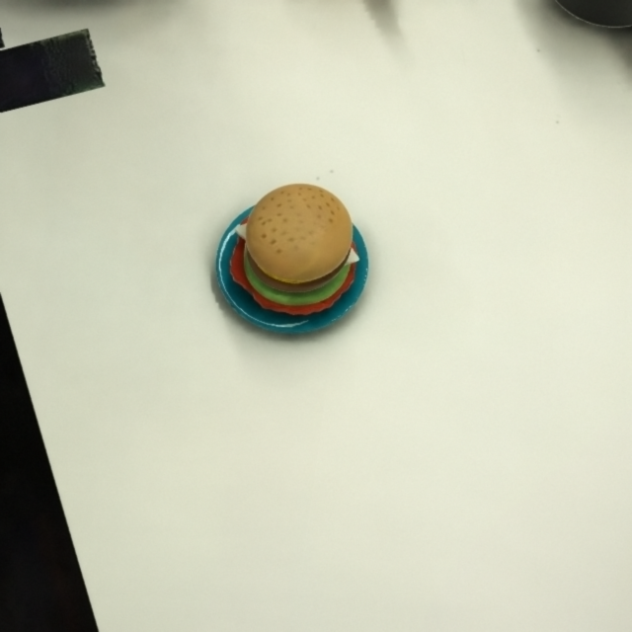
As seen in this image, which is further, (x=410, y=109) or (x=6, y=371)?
(x=6, y=371)

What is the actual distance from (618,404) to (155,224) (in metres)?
0.321

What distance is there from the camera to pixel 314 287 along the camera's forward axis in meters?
0.998

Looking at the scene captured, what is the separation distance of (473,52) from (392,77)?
0.199 ft

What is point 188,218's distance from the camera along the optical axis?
1.067 metres

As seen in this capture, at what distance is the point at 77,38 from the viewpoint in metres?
1.127

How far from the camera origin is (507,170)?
1086 millimetres

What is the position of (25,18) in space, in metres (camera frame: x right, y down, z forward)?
(-0.204, -0.209, 1.133)

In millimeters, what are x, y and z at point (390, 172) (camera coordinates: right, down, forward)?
(50, -96, 1084)

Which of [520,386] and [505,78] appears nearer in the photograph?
[520,386]

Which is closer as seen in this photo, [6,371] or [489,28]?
[489,28]

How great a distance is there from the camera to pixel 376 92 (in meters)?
1.110

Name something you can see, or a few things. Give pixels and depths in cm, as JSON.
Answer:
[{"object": "tomato slice", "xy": [240, 271], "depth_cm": 101.9}, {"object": "toy hamburger", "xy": [314, 224], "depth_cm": 98.4}]

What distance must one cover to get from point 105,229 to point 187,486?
18.7cm

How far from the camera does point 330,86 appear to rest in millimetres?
1112

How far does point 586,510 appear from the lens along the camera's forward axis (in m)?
0.985

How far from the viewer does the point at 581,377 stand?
102.2cm

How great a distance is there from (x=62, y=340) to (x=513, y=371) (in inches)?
11.30
